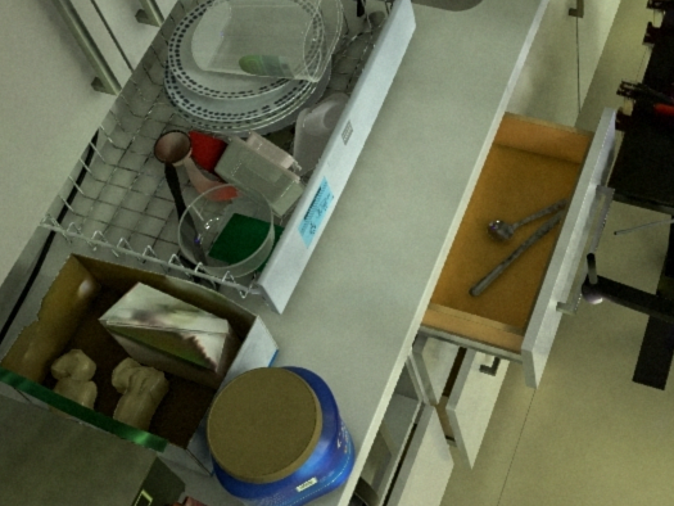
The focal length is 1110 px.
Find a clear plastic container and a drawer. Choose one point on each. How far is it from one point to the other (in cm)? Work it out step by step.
Clear plastic container: pixel (280, 18), depth: about 174.1 cm
Drawer: pixel (520, 296), depth: about 181.6 cm
Gap in the image plane: about 58.7 cm
Depth gap = 181.6 - 174.1 = 7.5 cm
Total distance = sqrt(gap in the image plane^2 + depth gap^2) = sqrt(58.7^2 + 7.5^2) = 59.2 cm
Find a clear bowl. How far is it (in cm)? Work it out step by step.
Location: (215, 207)
Opposite edges: (177, 230), (274, 230)
Size in pixels = 274 - 177 = 97 px
Physical size: about 14.9 cm
Distance from the camera = focal length * physical size / size in pixels = 1110 * 14.9 / 97 = 170.5 cm
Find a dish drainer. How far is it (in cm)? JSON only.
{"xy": [315, 207], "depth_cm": 165.1}
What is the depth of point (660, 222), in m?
1.380
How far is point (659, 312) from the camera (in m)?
1.338
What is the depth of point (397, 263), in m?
1.690
